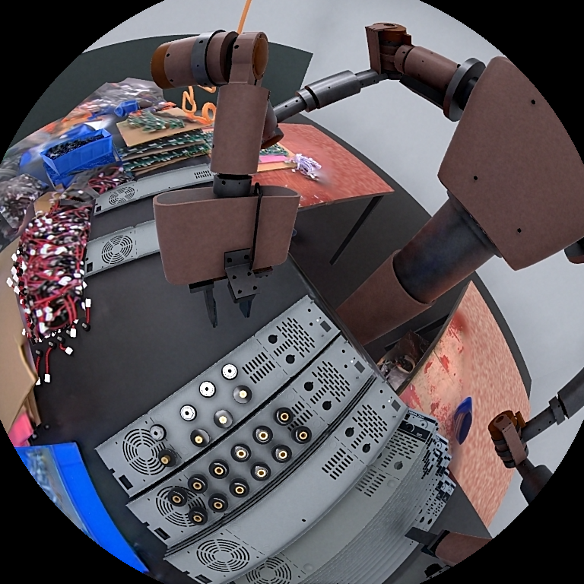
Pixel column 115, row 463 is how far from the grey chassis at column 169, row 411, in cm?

It comes to 16.1 centimetres.

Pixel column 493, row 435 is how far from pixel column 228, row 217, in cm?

It comes to 56.4 centimetres.

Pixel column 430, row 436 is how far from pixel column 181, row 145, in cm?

It comes to 109.6 centimetres.

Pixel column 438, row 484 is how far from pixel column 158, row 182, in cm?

It comes to 113.5 centimetres.

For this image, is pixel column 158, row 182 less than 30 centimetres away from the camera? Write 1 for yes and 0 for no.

0

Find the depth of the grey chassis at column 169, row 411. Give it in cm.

It's about 28.9 centimetres away.

